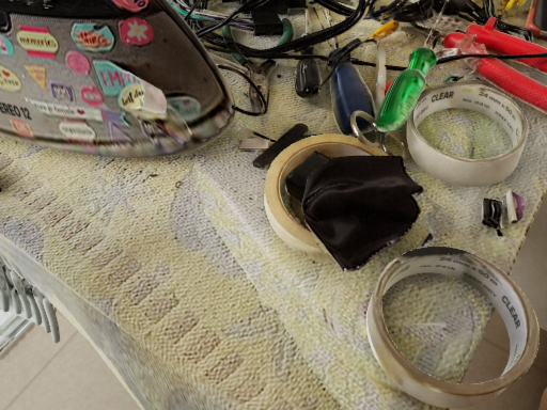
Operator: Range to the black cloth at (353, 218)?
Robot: 32.2 cm.
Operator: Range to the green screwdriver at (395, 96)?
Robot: 37.1 cm.
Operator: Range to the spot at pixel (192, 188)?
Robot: 37.3 cm.
